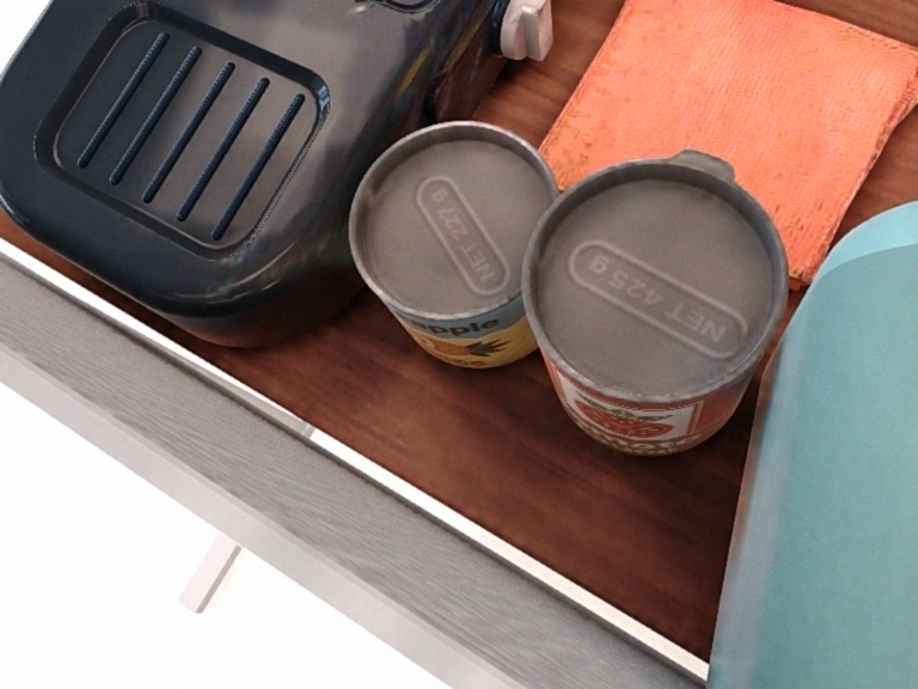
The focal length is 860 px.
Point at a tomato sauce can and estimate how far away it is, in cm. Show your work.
Pixel: (623, 311)
Endpoints: (541, 350), (786, 253)
Apparent span = sqrt((786 - 541)^2 + (350 - 253)^2) = 264 px
Real span: about 6.5 cm
Distance from the camera = focal length * real span / apparent span = 860 * 6.5 / 264 = 21.2 cm
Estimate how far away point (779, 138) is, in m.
0.296
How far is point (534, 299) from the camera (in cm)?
22.6
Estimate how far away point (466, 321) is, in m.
0.253
